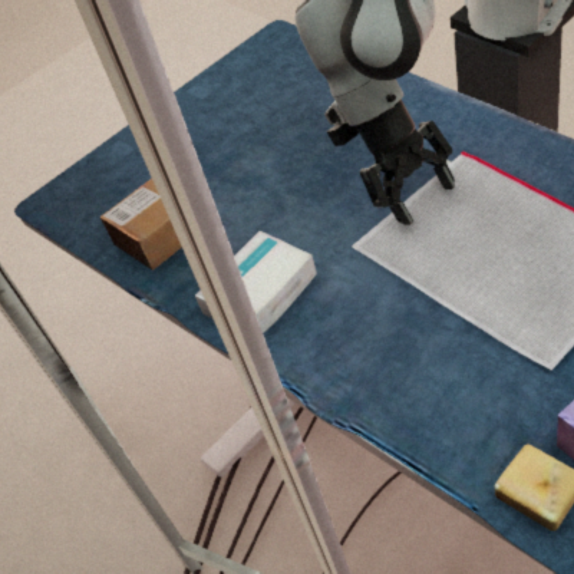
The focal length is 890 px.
1. How much is the distance from the yellow block at pixel (533, 482) to the white mesh zipper bag at pixel (538, 276)? Tell me briefly.
I'd say 323 mm.
2. Is the yellow block at pixel (533, 482) more than 40 mm wide, edge to edge? (Y/N)
Y
